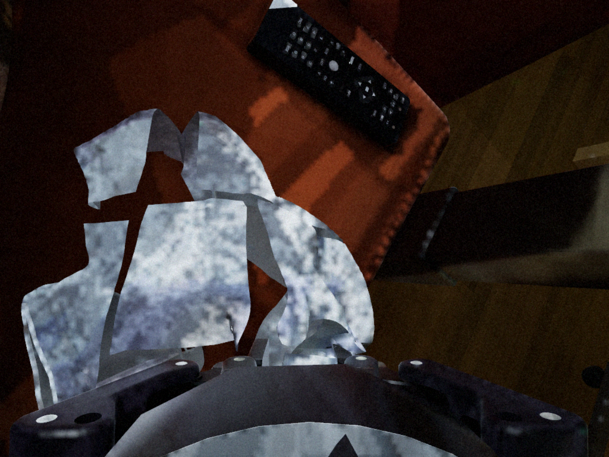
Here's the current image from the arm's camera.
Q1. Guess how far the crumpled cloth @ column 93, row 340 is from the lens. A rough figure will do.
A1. 15 centimeters

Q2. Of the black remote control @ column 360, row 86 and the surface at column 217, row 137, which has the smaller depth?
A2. The surface at column 217, row 137

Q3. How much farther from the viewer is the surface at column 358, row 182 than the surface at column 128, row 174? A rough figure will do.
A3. 19 centimeters

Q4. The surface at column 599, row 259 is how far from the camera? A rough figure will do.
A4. 24 centimeters

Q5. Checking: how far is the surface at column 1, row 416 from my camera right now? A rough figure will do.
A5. 25 centimeters

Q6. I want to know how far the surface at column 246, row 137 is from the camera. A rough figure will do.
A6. 33 centimeters

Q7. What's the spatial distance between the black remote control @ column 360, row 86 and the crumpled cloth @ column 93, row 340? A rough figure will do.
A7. 30 centimeters

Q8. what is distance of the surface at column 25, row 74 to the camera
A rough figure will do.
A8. 26 centimeters

